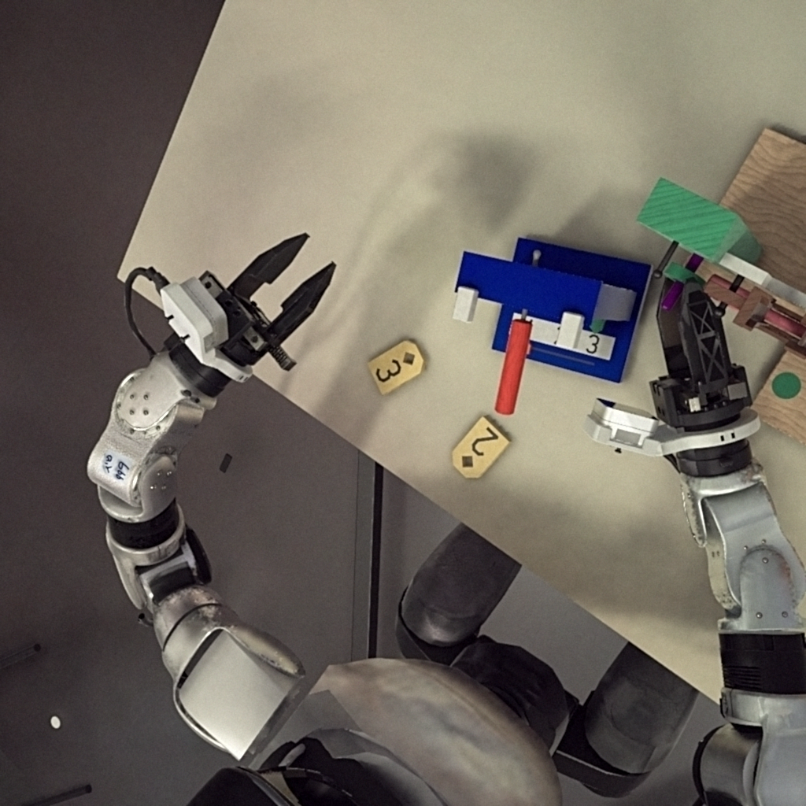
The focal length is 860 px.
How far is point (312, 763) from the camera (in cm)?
57.0
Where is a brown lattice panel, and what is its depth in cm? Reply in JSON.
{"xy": [748, 316], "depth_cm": 53.0}
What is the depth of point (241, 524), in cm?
192.9
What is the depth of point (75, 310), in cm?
210.4
